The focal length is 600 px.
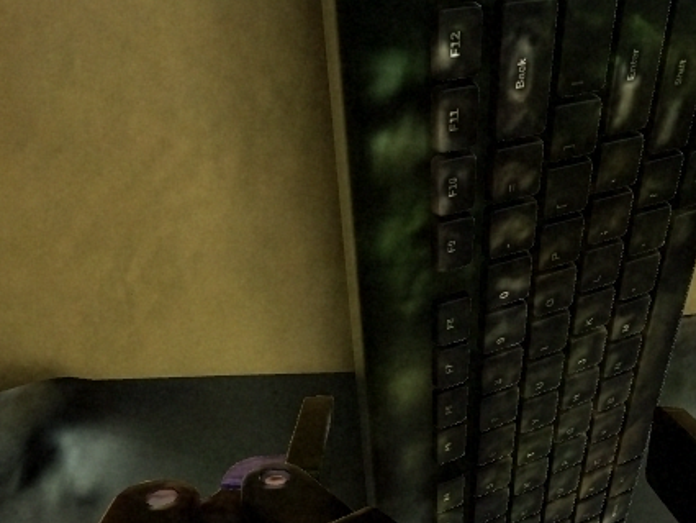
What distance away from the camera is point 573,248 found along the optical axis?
195 millimetres

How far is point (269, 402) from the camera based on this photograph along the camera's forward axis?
225 mm

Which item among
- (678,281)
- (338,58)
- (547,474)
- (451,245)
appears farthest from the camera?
(547,474)

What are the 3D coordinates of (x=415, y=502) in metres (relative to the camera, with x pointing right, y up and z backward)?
(0.027, -0.095, -0.235)

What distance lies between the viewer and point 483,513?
25.1cm

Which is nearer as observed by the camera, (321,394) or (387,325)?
(387,325)

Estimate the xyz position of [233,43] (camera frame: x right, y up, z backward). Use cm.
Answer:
(-3.0, 5.7, -16.3)

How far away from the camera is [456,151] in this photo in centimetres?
16.5

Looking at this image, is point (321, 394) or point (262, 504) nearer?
point (262, 504)

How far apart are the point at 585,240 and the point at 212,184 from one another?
4.73 inches

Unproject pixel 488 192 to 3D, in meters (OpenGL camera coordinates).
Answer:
(0.041, 0.020, -0.173)

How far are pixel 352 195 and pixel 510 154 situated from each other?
4.6 centimetres

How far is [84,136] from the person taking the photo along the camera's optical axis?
0.17 m

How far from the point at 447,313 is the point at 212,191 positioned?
3.17 inches

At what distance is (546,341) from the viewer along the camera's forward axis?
21.2cm

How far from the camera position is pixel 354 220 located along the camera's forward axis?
16.8 cm

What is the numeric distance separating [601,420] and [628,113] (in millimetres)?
136

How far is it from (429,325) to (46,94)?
12.3 cm

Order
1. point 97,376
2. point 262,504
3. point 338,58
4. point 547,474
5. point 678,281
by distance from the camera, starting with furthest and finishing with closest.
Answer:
point 547,474 → point 678,281 → point 97,376 → point 338,58 → point 262,504

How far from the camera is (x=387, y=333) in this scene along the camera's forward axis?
0.618 feet

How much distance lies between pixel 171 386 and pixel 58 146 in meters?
0.09

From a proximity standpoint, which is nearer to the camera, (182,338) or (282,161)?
(282,161)

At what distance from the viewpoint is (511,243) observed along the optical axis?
184 millimetres
